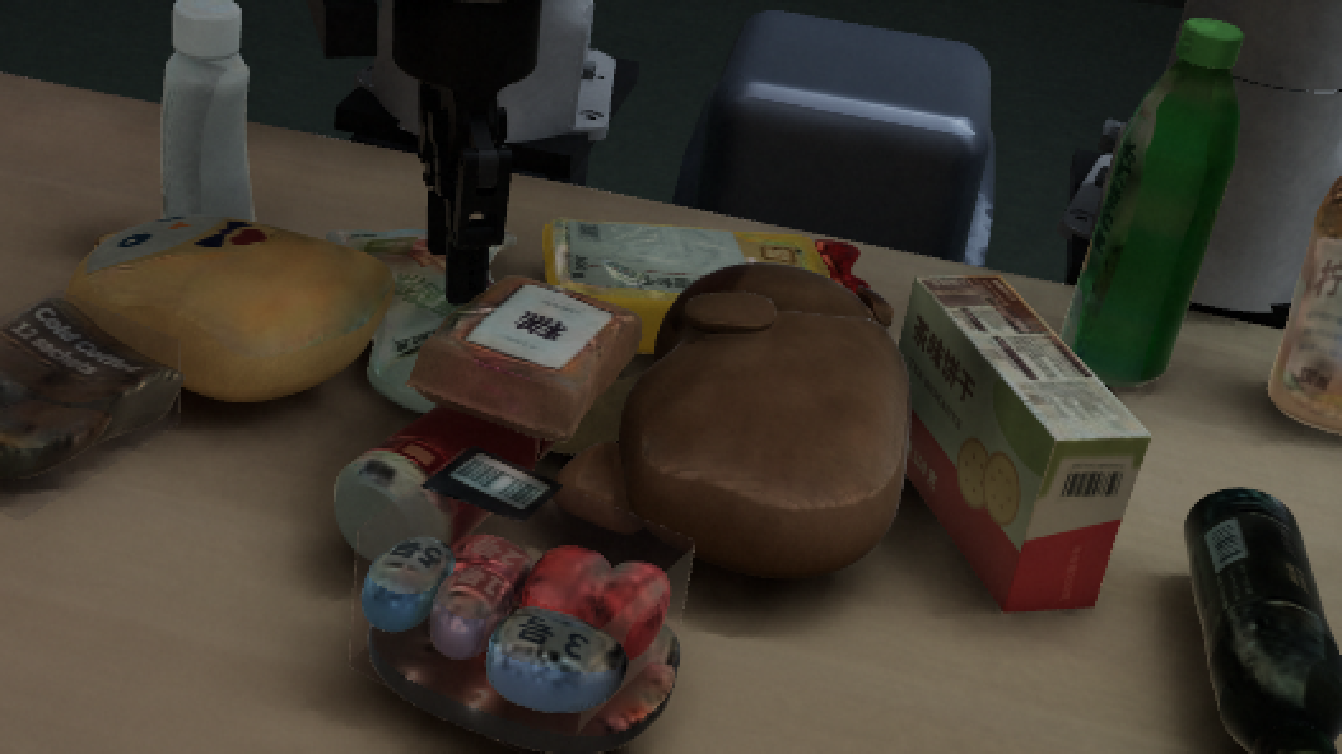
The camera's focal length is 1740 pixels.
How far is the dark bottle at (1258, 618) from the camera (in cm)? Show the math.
Real size ≈ 5.0 cm
Endpoints: (1202, 630), (1322, 606)
Size in pixels = sqrt((1322 - 1202)^2 + (630 - 606)^2) = 122 px
Distance from the camera = focal length * real size / size in pixels = 1740 * 5.0 / 122 = 71.3 cm
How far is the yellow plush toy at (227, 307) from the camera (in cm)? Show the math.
Real size ≈ 15.7 cm
Endpoints: (79, 267), (366, 345)
Size in pixels = sqrt((366 - 79)^2 + (345 - 267)^2) = 297 px
Distance from the camera = focal length * real size / size in pixels = 1740 * 15.7 / 297 = 92.0 cm
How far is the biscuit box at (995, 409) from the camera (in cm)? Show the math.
Real size ≈ 16.5 cm
Endpoints: (911, 292), (1107, 566)
Size in pixels = sqrt((1107 - 911)^2 + (566 - 292)^2) = 337 px
Distance from the camera = focal length * real size / size in pixels = 1740 * 16.5 / 337 = 85.2 cm
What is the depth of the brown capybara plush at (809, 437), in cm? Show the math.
Real size ≈ 13.4 cm
Endpoints: (654, 353), (902, 488)
Size in pixels = sqrt((902 - 654)^2 + (488 - 353)^2) = 282 px
Distance from the camera = focal length * real size / size in pixels = 1740 * 13.4 / 282 = 82.7 cm
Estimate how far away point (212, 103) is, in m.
0.97
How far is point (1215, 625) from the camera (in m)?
0.74
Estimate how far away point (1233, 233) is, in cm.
106.5
